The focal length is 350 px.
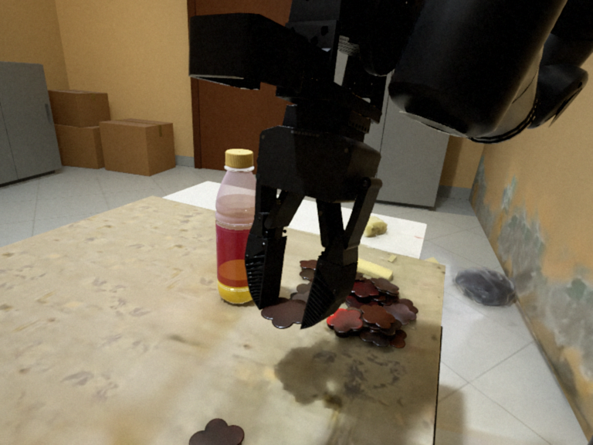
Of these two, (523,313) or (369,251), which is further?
(523,313)

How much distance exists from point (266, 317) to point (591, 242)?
4.190 feet

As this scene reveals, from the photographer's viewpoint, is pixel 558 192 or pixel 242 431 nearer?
pixel 242 431

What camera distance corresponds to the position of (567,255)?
4.117 ft

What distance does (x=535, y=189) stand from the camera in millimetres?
1651

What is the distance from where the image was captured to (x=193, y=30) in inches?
6.75

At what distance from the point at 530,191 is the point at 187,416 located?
1.889 metres

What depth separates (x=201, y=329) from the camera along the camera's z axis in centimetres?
38.7

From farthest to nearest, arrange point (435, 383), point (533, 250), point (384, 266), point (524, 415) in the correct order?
point (533, 250) → point (524, 415) → point (384, 266) → point (435, 383)

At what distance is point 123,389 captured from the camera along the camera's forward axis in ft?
1.011

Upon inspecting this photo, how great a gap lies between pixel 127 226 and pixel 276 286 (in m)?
0.423

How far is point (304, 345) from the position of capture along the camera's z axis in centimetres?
37.4

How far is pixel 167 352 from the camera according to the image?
0.352 m

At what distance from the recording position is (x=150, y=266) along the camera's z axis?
19.92 inches

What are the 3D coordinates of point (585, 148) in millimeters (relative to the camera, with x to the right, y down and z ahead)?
(1047, -267, 1280)

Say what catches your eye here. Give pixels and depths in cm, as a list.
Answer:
- grey bag [499, 289]: 150.8 cm
- brown flower-shaped disc [377, 317]: 40.0 cm

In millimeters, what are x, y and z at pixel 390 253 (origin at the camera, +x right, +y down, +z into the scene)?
(157, 52, 592)

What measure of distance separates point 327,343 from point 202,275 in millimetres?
206
